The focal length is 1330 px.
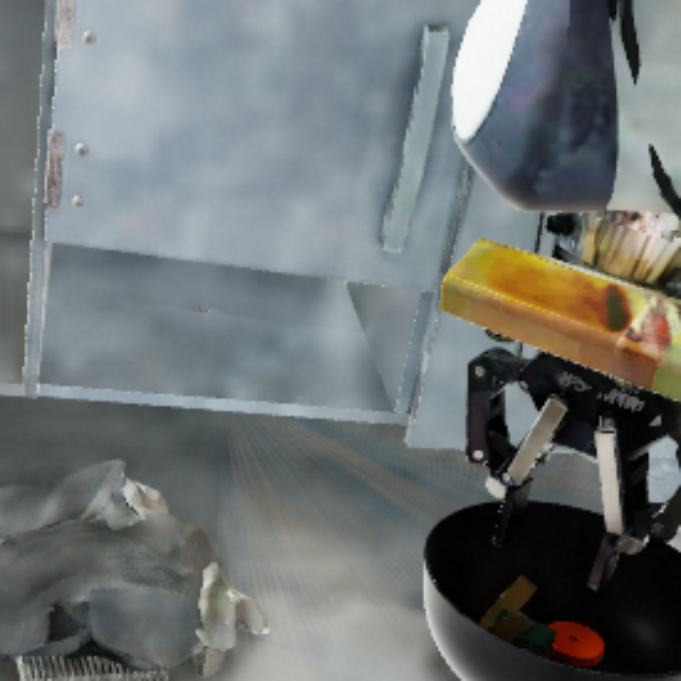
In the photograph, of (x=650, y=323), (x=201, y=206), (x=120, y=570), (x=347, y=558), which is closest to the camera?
(x=650, y=323)

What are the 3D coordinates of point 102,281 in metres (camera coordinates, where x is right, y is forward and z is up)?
(-0.183, 1.023, 0.046)

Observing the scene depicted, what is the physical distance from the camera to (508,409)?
881mm

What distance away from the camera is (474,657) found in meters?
0.71

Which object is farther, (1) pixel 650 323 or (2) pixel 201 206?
(2) pixel 201 206

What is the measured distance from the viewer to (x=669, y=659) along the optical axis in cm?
78.9

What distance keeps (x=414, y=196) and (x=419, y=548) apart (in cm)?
24.7

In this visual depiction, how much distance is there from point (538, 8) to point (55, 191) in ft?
1.24

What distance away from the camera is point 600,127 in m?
0.50

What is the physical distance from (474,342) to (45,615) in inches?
12.83

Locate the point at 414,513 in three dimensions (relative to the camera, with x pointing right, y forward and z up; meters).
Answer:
(0.051, 0.930, -0.121)

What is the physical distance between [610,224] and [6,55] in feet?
1.88

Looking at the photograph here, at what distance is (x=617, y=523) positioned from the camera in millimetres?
699

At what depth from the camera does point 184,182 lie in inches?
31.16

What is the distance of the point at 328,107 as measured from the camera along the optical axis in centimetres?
77.8

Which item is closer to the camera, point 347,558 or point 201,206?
point 201,206

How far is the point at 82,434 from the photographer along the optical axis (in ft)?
3.12
